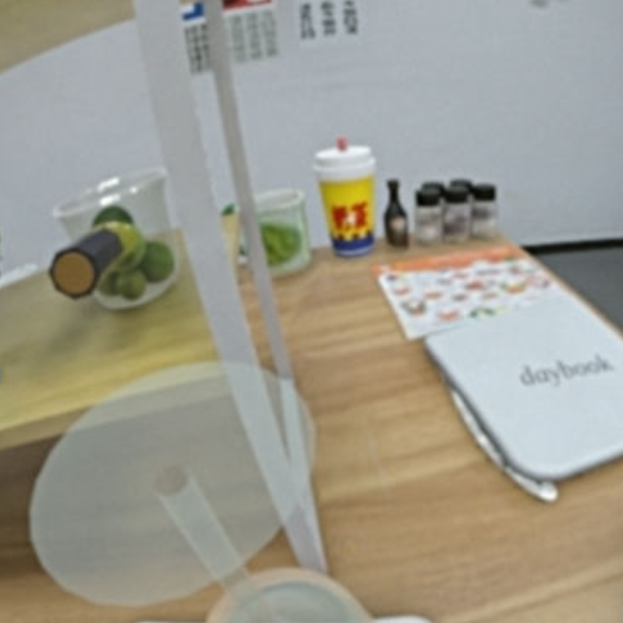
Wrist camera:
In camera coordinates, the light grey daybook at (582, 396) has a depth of 330 mm.
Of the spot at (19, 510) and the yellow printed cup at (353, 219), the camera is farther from the yellow printed cup at (353, 219).
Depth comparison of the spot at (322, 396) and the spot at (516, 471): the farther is the spot at (322, 396).
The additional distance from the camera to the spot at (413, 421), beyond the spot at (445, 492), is 67 mm.
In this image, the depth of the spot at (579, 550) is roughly 229 mm.
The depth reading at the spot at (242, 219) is 354 mm.
